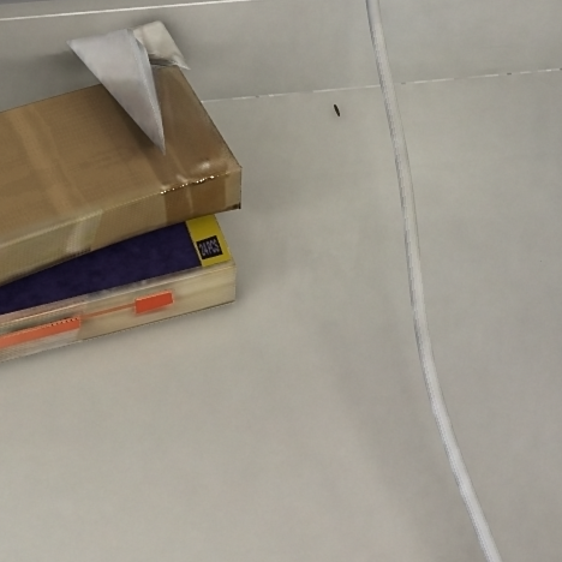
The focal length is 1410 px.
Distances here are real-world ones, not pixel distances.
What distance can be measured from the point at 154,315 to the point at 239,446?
12.1cm

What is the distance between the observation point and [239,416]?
0.997 m

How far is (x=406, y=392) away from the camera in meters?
1.016

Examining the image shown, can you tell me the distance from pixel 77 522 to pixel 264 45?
42.8 cm

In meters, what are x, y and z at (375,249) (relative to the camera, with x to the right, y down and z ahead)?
(0.073, -0.025, 1.096)

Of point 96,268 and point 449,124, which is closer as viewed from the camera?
point 96,268

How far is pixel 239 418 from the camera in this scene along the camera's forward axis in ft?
3.267

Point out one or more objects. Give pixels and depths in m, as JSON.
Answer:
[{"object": "brown cardboard box", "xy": [57, 183], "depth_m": 0.999}, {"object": "crumpled white paper", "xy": [123, 49], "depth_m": 1.002}]

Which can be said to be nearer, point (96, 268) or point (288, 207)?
point (96, 268)

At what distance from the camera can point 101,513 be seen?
0.945m

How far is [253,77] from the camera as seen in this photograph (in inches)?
46.27

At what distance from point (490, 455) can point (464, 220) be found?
0.704 feet

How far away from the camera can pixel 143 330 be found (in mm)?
1038

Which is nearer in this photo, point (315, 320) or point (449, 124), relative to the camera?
point (315, 320)

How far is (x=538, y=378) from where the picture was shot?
1028 mm

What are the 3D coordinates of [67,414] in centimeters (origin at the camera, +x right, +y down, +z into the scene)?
(-14.9, 9.4, 99.1)

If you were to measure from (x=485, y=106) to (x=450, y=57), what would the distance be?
51mm

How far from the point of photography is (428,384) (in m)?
0.929
